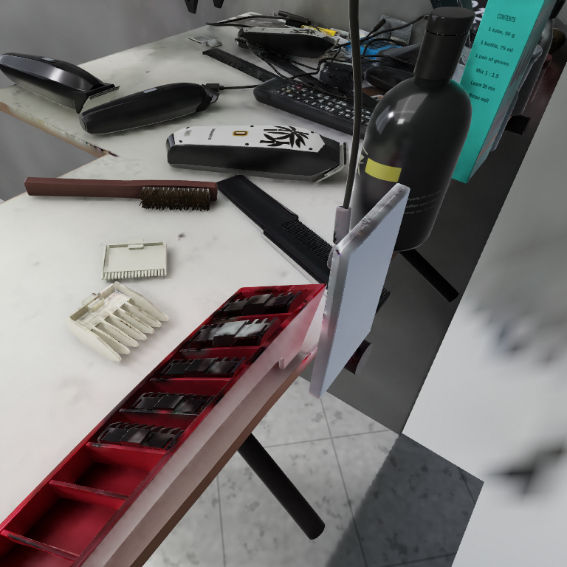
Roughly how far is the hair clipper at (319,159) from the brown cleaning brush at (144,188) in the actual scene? 16.5cm
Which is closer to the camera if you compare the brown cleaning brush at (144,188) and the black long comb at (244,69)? the brown cleaning brush
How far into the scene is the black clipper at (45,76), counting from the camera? 55.1cm
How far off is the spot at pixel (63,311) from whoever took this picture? 34.0cm
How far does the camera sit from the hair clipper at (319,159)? 46.2cm
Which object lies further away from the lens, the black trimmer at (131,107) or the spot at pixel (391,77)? the spot at pixel (391,77)
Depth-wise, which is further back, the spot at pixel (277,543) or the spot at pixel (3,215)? the spot at pixel (277,543)
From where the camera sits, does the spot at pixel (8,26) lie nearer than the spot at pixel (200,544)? nope
